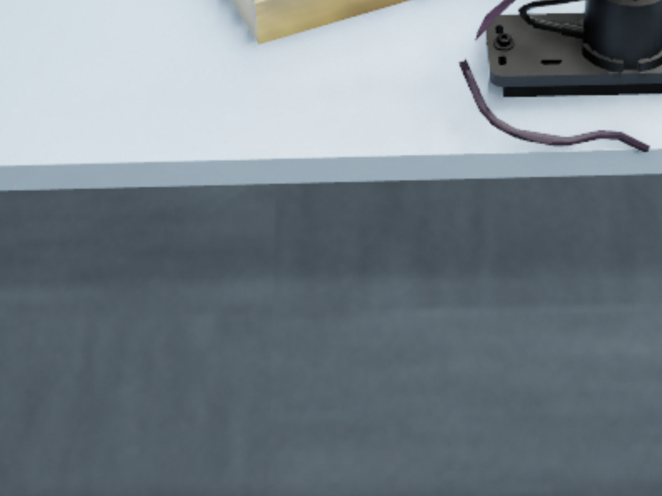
the surface at (637, 32)–the surface at (290, 15) distance: 0.26 m
the surface at (562, 142) depth estimate: 1.31 m
est. distance the surface at (649, 7) to the surface at (557, 80): 0.09 m
